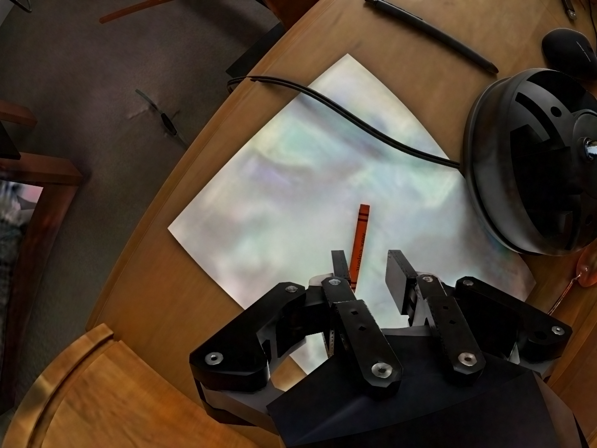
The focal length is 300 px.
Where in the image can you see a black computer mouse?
(578, 48)

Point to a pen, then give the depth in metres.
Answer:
[442, 36], 0.211 metres

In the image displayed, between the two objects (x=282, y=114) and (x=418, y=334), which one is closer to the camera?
(x=418, y=334)

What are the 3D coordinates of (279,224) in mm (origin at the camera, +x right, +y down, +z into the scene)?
(-15, 0, 237)

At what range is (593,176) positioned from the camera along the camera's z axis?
0.439ft

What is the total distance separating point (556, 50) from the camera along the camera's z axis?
19.0cm

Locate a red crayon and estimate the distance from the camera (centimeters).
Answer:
[353, 266], 22.7 centimeters

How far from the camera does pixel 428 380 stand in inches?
2.70

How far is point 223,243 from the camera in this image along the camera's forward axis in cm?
24.0

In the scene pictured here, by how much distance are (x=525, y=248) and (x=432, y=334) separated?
0.195 m

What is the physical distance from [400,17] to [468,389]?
28.3cm

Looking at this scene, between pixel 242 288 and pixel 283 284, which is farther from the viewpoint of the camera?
pixel 242 288

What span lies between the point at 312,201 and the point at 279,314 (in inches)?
5.52

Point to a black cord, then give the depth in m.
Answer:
(421, 156), 0.220 m

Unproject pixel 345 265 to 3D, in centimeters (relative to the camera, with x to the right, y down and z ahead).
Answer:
(2.3, 2.0, 14.5)

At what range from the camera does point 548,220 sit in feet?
0.564

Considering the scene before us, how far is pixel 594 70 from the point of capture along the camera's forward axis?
0.595 ft

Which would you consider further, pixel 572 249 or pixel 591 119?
pixel 572 249

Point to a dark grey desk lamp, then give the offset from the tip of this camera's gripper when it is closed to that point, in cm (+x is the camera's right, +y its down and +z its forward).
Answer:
(550,179), offset (15.6, -5.8, 0.1)

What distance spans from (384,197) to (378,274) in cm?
6.2

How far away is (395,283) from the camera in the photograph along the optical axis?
0.148m

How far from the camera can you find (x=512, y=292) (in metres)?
0.218
